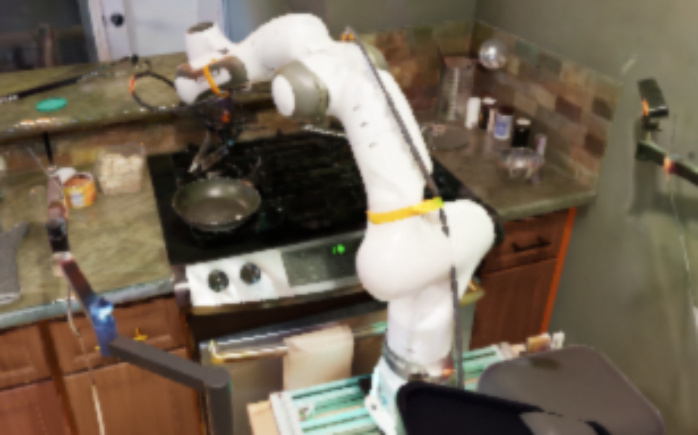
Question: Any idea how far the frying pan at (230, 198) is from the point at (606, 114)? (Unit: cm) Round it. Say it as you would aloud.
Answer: Ninety-five centimetres

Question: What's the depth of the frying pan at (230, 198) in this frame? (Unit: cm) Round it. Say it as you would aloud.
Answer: One hundred forty-five centimetres

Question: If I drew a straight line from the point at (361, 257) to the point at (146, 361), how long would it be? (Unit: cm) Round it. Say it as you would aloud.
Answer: Thirty-four centimetres

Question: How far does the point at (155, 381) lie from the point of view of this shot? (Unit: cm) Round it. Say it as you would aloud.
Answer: One hundred forty-four centimetres

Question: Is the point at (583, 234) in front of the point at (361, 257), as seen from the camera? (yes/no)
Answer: No

